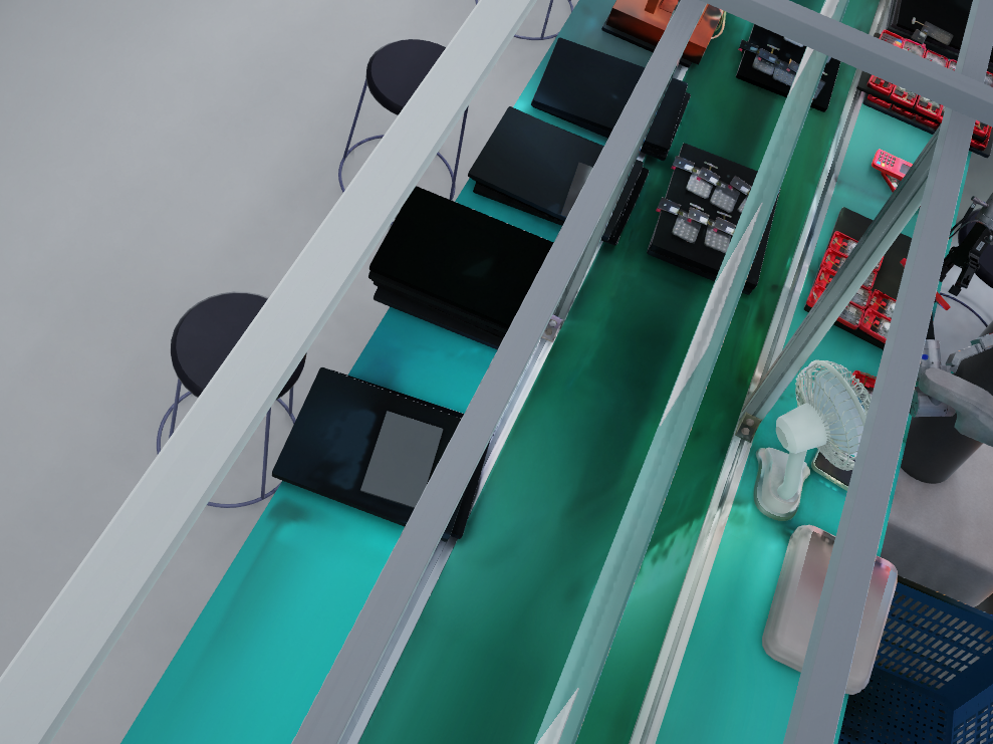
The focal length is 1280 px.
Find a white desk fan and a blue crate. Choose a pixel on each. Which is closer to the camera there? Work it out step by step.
White desk fan: pixel (822, 414), depth ≈ 238.9 cm
Blue crate: pixel (987, 690), depth ≈ 299.2 cm
Compare the depths: 238.9 < 299.2
Answer: white desk fan
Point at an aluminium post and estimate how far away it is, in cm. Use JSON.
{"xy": [850, 277], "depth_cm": 227.9}
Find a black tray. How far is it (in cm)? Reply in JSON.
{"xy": [340, 429], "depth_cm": 245.1}
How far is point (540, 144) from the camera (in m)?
3.000
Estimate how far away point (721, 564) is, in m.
2.441
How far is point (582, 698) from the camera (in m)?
1.313
